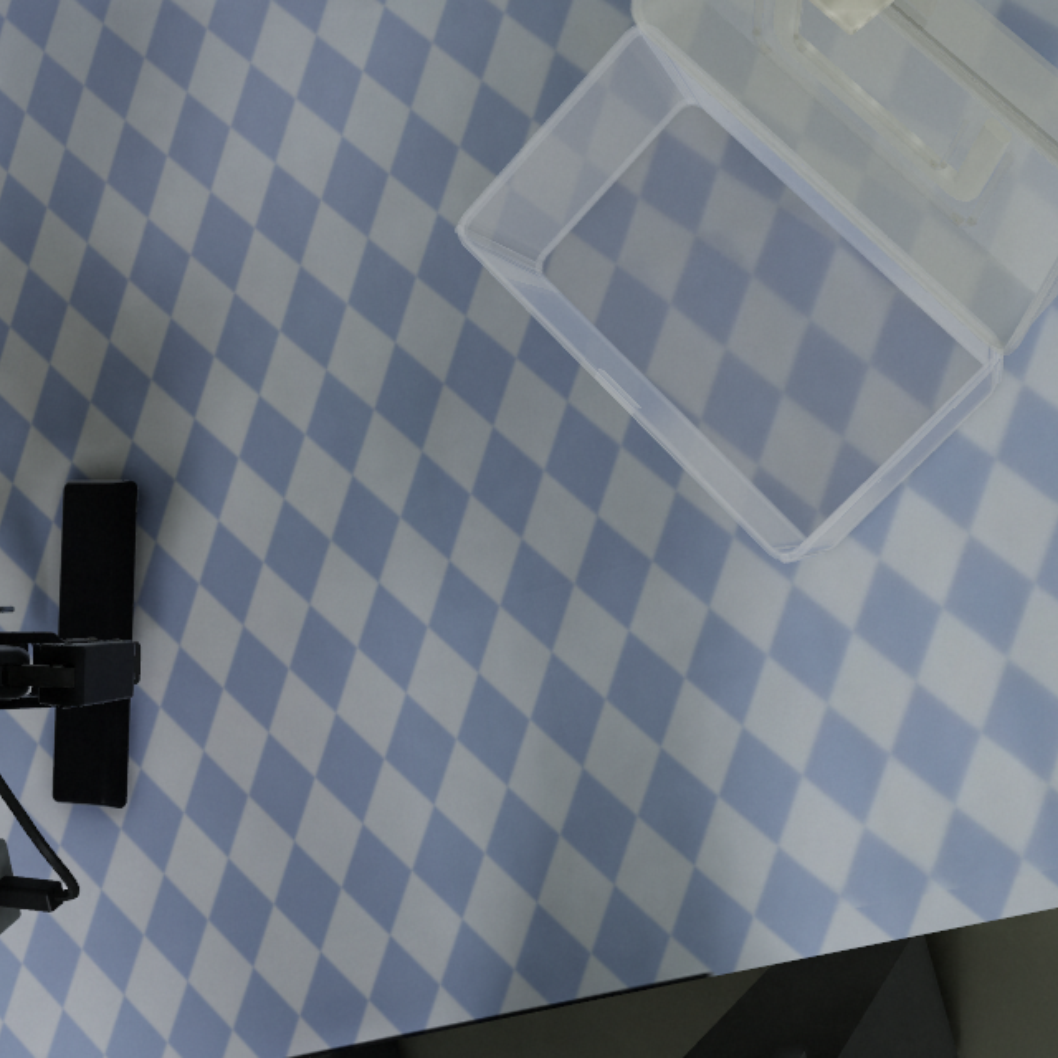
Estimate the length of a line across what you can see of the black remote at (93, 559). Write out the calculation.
Real span ≈ 3.9 cm
Edge pixels: (61, 559), (135, 561)
Span in the image = √((135 - 61)² + (561 - 559)²) = 74 px
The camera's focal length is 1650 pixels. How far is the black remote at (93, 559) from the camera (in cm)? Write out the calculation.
Depth = focal length · real span / span in the image = 1650 · 3.9 / 74 = 87.0 cm
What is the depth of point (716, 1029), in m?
1.140
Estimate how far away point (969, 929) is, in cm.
138.2
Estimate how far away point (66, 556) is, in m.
0.852
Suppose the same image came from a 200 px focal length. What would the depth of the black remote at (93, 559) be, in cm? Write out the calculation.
Depth = focal length · real span / span in the image = 200 · 3.9 / 74 = 10.5 cm
